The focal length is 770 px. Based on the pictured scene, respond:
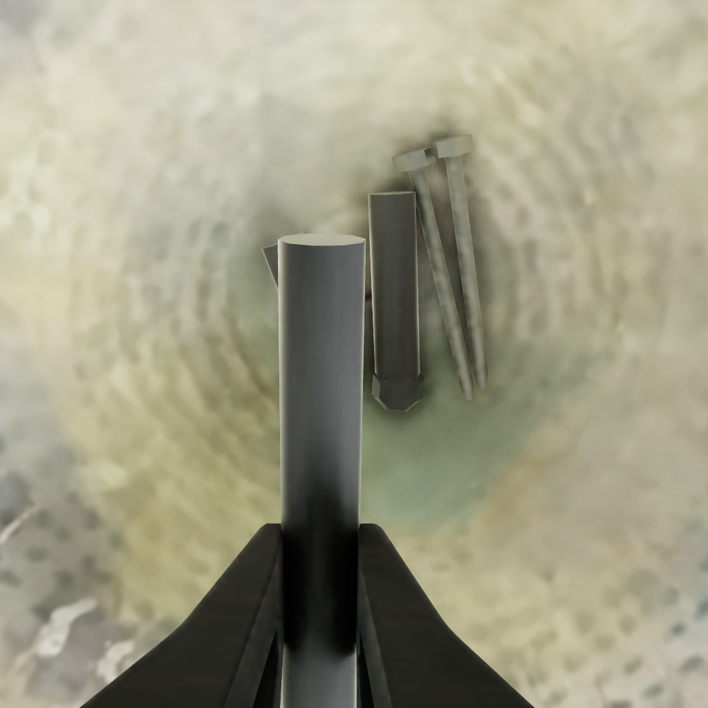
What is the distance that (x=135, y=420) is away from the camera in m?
0.266

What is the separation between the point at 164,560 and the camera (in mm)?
270

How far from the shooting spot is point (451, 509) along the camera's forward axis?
284mm

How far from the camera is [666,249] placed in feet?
0.821

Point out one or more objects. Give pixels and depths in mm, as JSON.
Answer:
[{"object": "metal bolt", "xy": [408, 160], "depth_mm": 252}, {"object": "dark bolt", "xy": [395, 297], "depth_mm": 261}]

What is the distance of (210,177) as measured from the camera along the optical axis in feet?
0.826

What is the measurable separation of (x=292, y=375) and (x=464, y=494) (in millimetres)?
198

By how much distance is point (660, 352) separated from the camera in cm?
26.0

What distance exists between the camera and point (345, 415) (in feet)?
0.327

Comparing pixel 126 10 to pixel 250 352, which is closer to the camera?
pixel 126 10

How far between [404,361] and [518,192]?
68 millimetres

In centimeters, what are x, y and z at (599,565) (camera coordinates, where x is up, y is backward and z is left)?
(-7.4, -27.2, -8.6)

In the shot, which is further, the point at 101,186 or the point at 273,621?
the point at 101,186

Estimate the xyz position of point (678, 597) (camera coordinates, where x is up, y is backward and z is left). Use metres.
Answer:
(-0.082, -0.262, -0.110)

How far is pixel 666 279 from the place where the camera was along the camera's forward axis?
25.3 centimetres

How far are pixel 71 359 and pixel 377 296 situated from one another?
10.3 centimetres

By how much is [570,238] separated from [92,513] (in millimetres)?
186

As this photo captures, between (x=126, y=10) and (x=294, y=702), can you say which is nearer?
(x=294, y=702)
